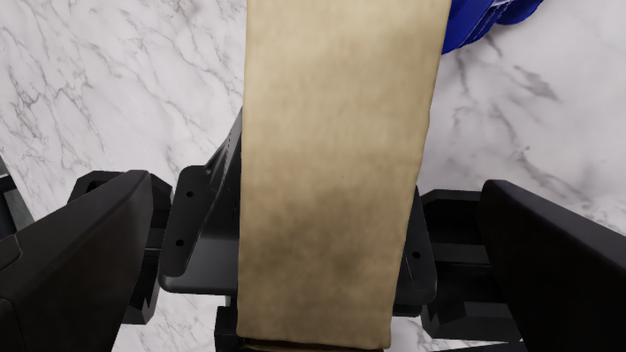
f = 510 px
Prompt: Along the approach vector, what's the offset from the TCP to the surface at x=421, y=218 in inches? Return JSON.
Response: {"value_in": 2.7}

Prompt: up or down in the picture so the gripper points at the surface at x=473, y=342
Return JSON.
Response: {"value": "down"}

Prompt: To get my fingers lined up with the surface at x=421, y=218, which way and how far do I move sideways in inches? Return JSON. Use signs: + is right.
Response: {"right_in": 1.9}

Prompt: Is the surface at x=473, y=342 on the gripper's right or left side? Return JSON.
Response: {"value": "right"}

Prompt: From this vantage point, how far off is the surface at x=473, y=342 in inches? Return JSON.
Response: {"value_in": 17.1}

